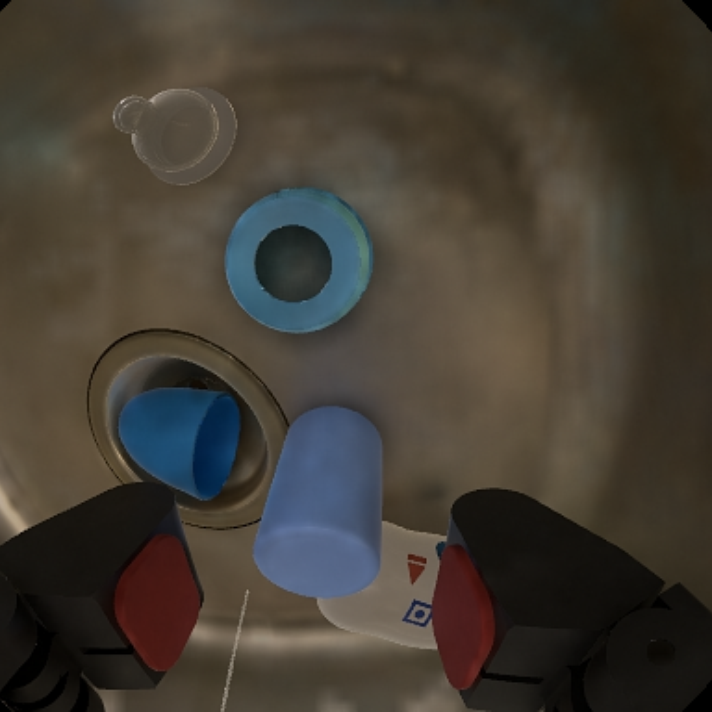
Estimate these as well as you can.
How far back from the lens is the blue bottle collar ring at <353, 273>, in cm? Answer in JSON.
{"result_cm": 9.6}
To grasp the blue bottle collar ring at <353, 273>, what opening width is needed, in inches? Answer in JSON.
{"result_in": 1.8}
